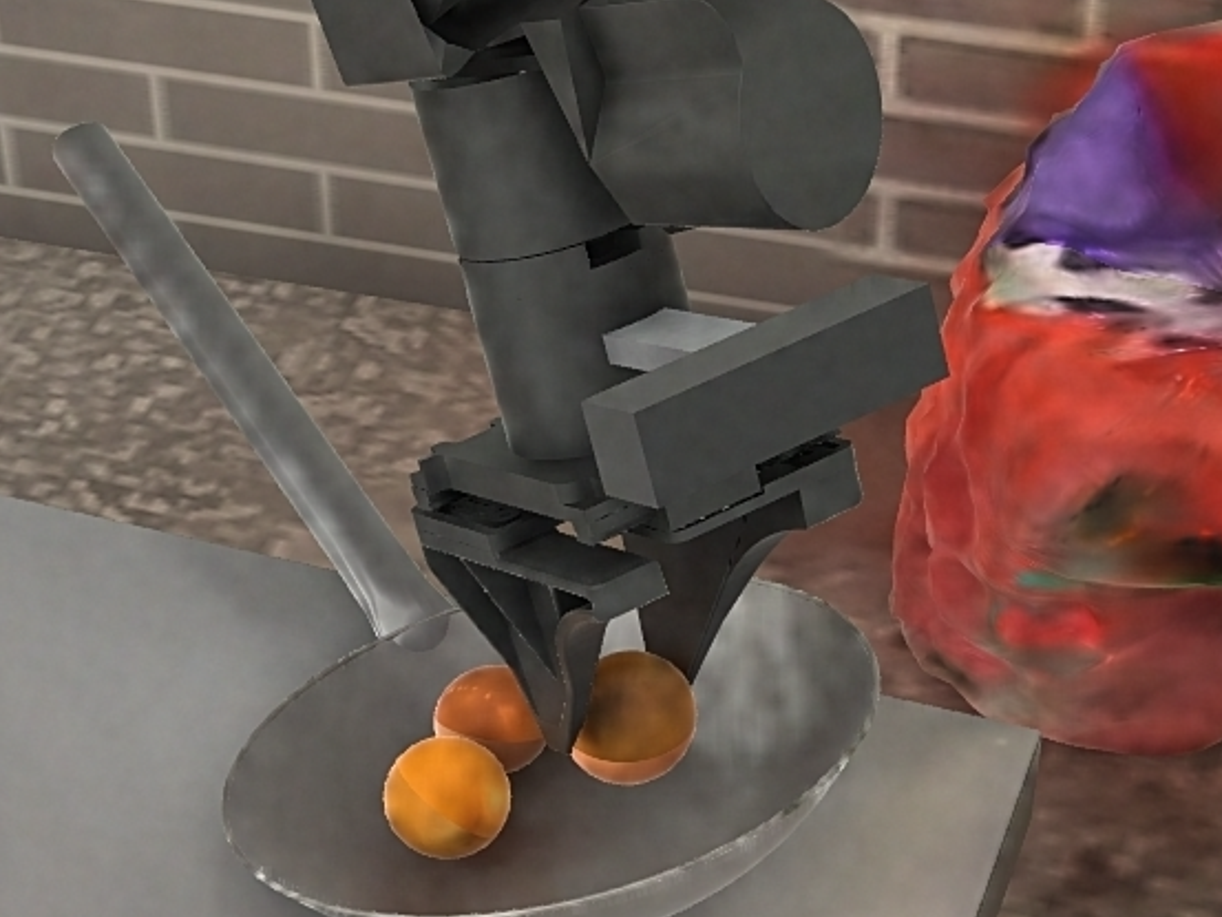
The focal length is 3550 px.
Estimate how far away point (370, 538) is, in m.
1.132
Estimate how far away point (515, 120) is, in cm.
90.8
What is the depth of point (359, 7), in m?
0.890
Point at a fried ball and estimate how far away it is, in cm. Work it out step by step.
Pixel: (641, 728)
Edges: (620, 784), (658, 656)
Size in pixels = √((658 − 620)² + (784 − 656)²) = 134 px
Physical size ≈ 3.8 cm
Distance from the camera = focal length × physical size ÷ size in pixels = 3550 × 3.8 ÷ 134 = 100.7 cm
